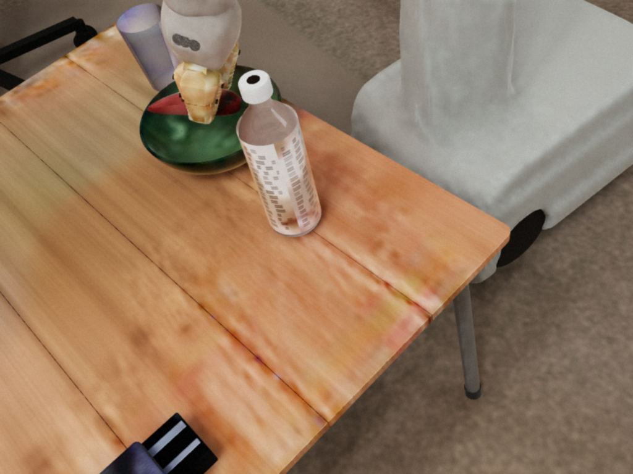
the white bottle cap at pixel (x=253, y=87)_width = 3.1 cm
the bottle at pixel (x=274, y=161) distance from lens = 67.1 cm
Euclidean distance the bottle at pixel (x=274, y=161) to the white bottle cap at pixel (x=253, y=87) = 8.3 cm
